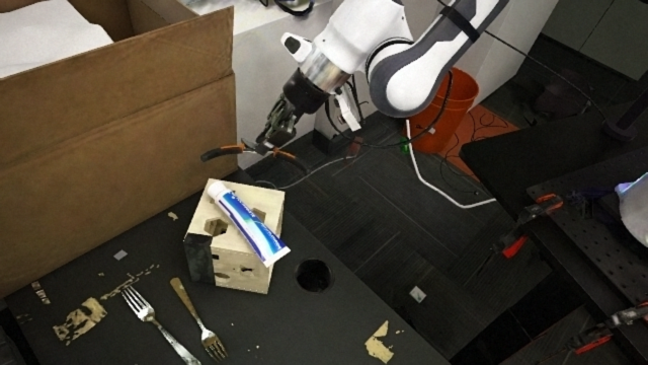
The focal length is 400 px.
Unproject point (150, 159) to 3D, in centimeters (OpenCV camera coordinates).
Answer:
(-31.2, -4.1, 72.3)

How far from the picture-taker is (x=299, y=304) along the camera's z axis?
751mm

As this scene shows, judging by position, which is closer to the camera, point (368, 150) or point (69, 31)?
point (69, 31)

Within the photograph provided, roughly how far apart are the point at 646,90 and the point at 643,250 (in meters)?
0.367

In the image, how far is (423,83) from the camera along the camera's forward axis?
58.4 centimetres

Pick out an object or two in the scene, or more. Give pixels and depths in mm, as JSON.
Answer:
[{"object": "silver fork", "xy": [150, 312], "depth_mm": 703}, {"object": "pliers", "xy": [232, 149], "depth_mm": 752}, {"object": "toothpaste tube", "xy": [236, 209], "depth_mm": 664}]

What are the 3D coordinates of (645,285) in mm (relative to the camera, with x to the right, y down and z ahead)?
(515, 165, 643)

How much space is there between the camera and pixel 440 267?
172.3 centimetres

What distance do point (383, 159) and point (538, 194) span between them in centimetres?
136.8

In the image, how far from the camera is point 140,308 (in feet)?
2.294

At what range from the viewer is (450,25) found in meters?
0.556

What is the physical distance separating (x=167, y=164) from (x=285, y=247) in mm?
291

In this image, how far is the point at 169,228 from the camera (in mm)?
818

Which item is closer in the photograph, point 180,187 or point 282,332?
point 282,332

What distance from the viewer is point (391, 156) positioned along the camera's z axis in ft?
6.986

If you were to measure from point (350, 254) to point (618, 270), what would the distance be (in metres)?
1.119

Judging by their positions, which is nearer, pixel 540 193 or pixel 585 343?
pixel 585 343

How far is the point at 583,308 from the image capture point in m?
1.686
